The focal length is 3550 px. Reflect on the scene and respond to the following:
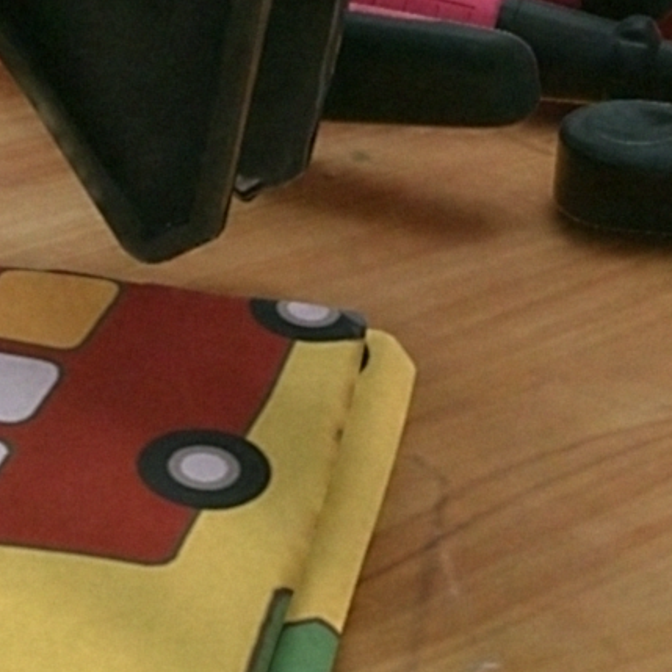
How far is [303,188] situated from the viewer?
52.9 centimetres

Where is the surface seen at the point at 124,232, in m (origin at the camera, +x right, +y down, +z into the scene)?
(-0.027, -0.013, 0.454)

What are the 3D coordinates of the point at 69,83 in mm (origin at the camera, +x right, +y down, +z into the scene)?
(-34, -32, 450)

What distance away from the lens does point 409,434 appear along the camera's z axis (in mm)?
458

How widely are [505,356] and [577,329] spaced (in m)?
0.01

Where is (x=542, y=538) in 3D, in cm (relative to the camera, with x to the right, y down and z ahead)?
(2.5, 2.5, 43.4)

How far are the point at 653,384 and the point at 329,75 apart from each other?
0.207 ft

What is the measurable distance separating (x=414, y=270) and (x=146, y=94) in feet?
0.22

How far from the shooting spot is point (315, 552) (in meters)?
0.42

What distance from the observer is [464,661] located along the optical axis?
1.336 feet

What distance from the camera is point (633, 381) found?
18.61 inches

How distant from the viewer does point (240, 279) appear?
50.0 cm

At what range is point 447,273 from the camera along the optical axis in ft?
1.65

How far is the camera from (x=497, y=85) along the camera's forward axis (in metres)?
0.51

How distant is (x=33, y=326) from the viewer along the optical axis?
46.6cm
